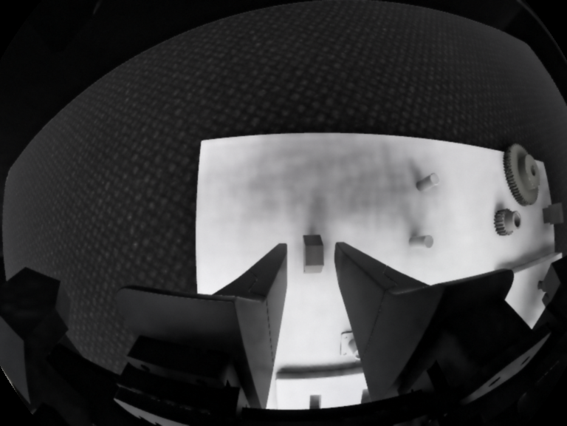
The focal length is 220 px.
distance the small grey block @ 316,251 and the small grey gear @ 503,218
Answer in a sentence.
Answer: Taking depth into account, the small grey block @ 316,251 and the small grey gear @ 503,218 are 16.4 cm apart.
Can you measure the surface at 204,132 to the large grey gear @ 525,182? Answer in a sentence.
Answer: A straight line from the surface at 204,132 to the large grey gear @ 525,182 would be 28.9 cm long.
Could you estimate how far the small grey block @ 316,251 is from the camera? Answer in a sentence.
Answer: The camera's distance to the small grey block @ 316,251 comes out to 10.6 cm.
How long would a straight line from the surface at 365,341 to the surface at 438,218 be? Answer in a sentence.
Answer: The estimated distance from the surface at 438,218 to the surface at 365,341 is 11.1 cm.
